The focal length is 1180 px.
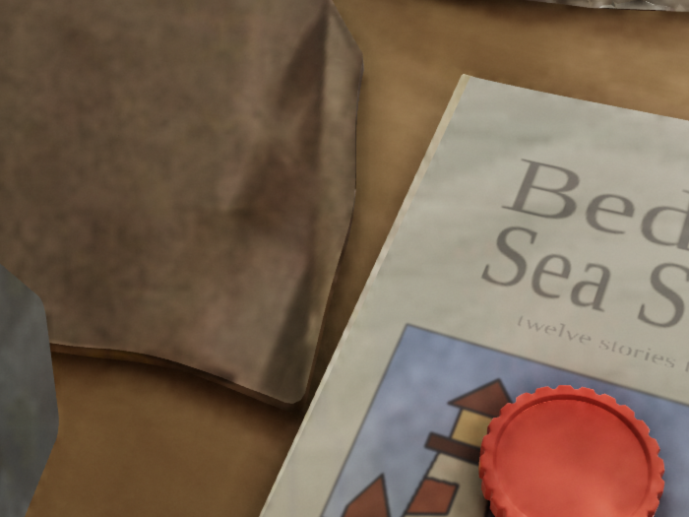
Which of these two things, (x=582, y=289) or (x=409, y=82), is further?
(x=409, y=82)

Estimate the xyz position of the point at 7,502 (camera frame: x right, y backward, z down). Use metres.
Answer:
(-0.022, -0.080, 0.016)

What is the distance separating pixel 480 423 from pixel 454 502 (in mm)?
17

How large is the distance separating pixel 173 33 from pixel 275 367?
0.105 metres

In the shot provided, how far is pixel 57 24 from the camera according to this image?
1.044 ft

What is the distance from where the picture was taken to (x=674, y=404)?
0.228m

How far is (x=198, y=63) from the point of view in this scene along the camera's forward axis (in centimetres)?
30.9

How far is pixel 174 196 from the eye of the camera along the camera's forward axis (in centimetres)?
28.7

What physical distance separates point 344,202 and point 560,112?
0.182ft

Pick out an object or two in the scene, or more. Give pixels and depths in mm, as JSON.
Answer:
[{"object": "red disc", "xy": [573, 477], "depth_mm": 218}]

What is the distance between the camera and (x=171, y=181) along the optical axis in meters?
0.290

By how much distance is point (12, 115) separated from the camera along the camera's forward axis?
0.302m

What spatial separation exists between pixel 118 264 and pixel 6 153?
4.6 cm

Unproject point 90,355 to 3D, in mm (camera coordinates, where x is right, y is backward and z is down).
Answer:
(-58, -271, 22)

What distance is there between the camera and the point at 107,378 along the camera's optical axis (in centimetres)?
26.9

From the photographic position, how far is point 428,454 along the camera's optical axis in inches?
9.02

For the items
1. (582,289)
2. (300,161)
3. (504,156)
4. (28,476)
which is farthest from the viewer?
(300,161)

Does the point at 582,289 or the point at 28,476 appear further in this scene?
the point at 582,289
